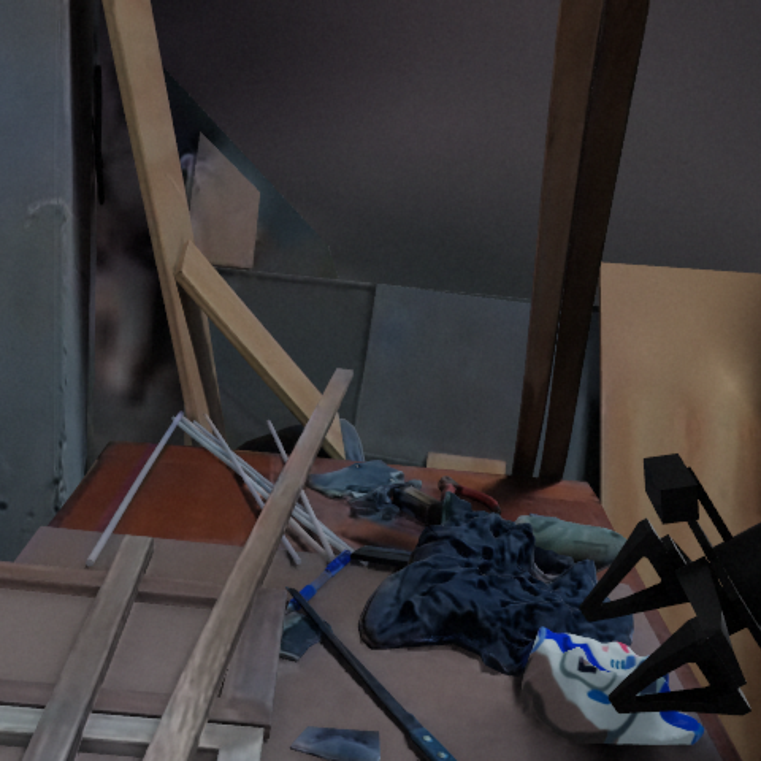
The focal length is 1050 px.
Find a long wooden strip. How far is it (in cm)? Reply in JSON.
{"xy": [110, 614], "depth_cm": 83.4}
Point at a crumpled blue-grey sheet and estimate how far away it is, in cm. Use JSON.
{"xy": [344, 484], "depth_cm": 123.5}
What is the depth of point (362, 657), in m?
0.859
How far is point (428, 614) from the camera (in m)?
0.877
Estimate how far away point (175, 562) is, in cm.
99.2
